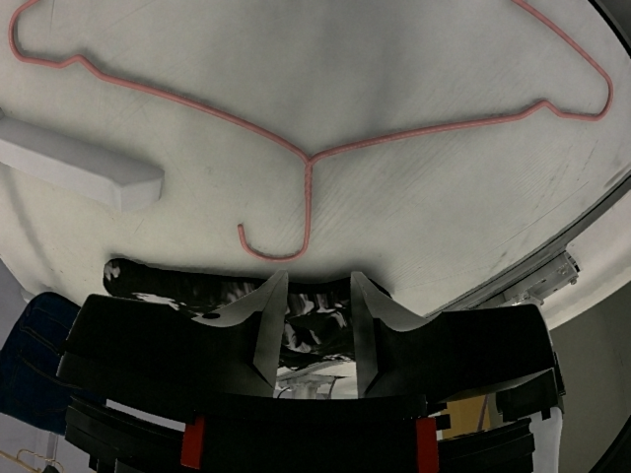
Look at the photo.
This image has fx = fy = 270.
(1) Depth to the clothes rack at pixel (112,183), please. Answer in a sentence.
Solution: I'd say 13.3 centimeters.
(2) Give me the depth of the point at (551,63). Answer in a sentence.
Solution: I'd say 9.0 centimeters.
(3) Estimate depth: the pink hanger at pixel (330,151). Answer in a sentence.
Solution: The depth is 14.6 centimeters.
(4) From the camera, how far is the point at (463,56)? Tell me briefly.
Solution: 10.0 centimeters from the camera.
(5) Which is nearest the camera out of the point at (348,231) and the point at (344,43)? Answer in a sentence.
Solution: The closer one is the point at (344,43).
